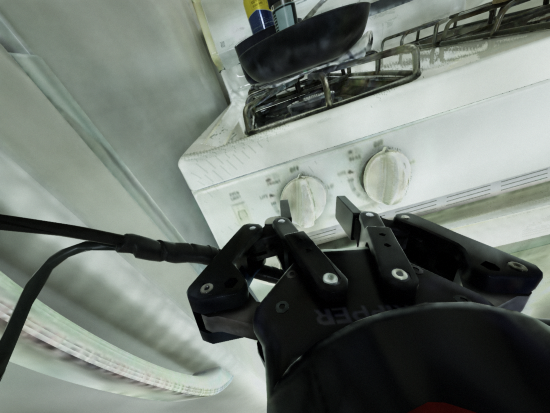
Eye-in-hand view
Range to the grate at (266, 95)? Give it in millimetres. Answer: 246mm
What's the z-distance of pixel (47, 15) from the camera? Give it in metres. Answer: 0.144m
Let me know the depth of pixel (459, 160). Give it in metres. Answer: 0.205m
